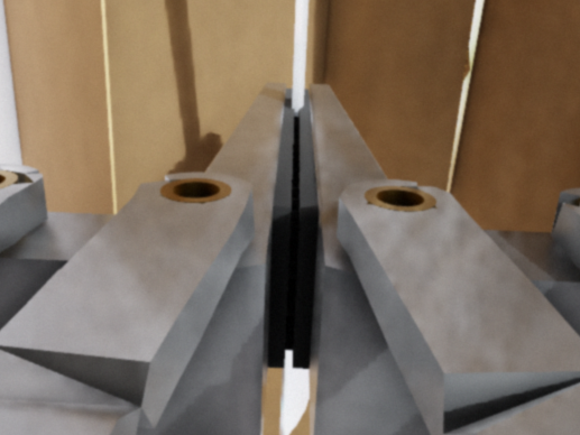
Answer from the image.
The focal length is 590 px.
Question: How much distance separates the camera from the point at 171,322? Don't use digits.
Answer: Thirty-one millimetres

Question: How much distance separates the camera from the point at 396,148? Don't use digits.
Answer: One hundred eighty-six millimetres

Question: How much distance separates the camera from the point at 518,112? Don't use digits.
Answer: One hundred fifty-nine millimetres

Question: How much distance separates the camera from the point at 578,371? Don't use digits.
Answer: Twenty-nine millimetres

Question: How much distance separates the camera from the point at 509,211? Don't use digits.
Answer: One hundred sixty-seven millimetres

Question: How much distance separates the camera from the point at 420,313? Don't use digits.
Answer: Thirty-three millimetres

